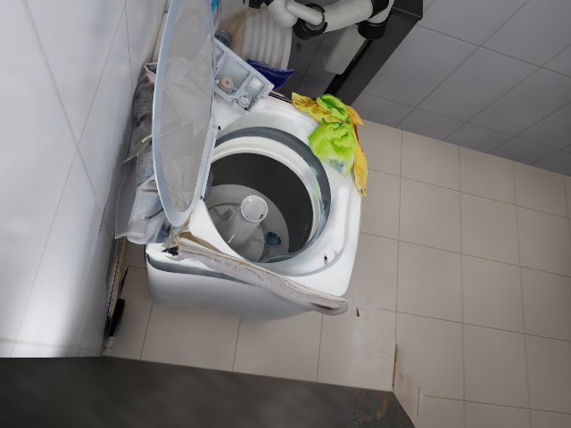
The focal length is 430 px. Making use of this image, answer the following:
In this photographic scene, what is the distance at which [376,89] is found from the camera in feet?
8.250

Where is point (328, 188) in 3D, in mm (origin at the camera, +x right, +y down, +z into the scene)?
(160, -94, 1606)

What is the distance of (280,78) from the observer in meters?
1.446

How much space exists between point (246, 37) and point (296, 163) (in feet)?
1.949

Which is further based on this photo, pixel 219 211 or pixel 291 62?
pixel 291 62

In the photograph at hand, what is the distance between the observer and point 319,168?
5.323 feet

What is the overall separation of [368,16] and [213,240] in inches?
31.63

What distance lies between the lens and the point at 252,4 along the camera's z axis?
1537 millimetres

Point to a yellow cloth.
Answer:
[309, 104]

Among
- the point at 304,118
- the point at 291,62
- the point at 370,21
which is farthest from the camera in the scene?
the point at 291,62

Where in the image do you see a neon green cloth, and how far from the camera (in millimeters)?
(341, 138), 1474 millimeters

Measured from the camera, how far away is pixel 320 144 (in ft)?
4.888

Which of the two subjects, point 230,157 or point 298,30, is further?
point 230,157

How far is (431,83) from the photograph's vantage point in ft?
7.898

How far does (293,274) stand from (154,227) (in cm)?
45.2

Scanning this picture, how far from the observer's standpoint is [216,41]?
4.385ft

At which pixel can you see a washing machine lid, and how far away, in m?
(178, 149), 0.974 m

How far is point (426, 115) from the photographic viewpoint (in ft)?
8.833

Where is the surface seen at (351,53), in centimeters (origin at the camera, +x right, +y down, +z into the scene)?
(25.1, -60.9, 164.5)

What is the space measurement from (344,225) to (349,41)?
26.59 inches
